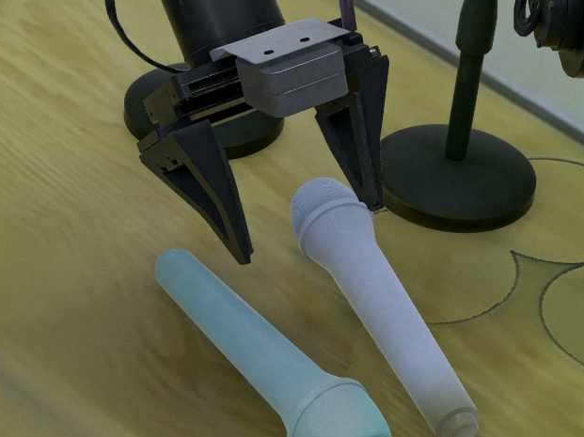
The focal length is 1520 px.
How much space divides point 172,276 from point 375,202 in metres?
0.160

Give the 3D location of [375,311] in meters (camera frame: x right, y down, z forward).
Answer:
(0.049, 0.055, 0.892)

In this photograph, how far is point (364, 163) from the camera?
0.810 meters

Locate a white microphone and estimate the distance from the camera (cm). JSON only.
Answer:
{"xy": [345, 229], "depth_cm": 93.3}

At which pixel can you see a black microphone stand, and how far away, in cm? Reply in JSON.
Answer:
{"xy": [476, 189], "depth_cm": 101.9}

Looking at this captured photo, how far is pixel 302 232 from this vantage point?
94.5cm

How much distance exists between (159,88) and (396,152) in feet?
0.991

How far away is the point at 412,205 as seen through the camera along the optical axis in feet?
3.314

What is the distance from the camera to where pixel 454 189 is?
101.7 centimetres

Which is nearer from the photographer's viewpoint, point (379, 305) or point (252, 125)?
point (379, 305)

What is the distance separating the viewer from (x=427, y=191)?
1.016 meters

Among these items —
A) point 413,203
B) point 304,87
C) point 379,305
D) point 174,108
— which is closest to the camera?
point 304,87

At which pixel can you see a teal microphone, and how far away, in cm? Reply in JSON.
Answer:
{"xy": [324, 398], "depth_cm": 80.1}

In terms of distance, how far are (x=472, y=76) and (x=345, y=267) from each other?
16.9cm

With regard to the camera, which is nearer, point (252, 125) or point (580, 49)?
point (580, 49)

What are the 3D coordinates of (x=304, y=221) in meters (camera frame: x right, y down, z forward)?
(0.008, 0.002, 0.947)

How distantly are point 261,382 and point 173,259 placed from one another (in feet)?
0.391

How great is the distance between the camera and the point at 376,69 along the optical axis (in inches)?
31.37

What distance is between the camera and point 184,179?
80.5 centimetres

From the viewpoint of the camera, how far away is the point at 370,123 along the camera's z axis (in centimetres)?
80.2
